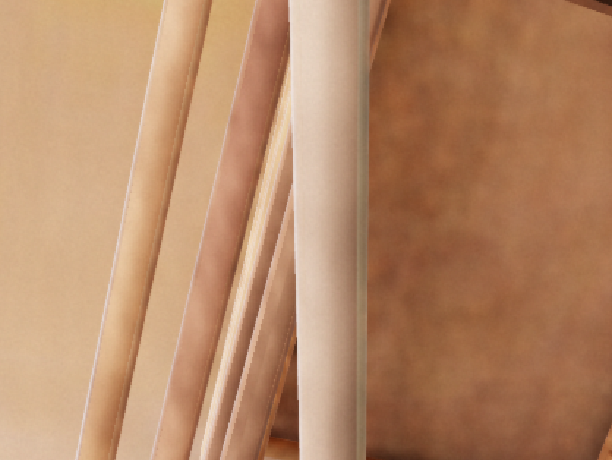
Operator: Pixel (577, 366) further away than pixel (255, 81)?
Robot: Yes
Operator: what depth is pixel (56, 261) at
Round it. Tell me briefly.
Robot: Looks like 29 cm.
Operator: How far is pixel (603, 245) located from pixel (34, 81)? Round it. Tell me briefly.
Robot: Roughly 14 cm.
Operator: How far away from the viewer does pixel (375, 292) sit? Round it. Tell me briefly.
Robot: 29 cm from the camera.
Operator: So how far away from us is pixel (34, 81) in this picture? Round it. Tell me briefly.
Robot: Its depth is about 27 cm.
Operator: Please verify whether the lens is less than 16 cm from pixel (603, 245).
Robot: No
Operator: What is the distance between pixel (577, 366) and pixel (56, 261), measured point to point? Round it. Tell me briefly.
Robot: It comes to 13 cm.
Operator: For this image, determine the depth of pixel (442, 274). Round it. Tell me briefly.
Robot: Roughly 29 cm from the viewpoint.
